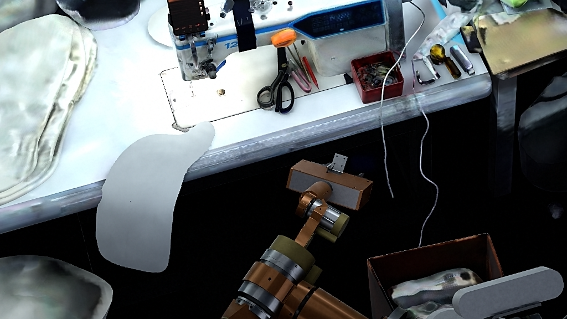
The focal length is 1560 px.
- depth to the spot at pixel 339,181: 10 feet
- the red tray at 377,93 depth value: 11 feet
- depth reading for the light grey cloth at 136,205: 11 feet
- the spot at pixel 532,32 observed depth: 11 feet
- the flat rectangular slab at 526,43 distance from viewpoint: 11 feet
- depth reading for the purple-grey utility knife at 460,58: 11 feet
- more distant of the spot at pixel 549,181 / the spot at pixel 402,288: The spot at pixel 549,181
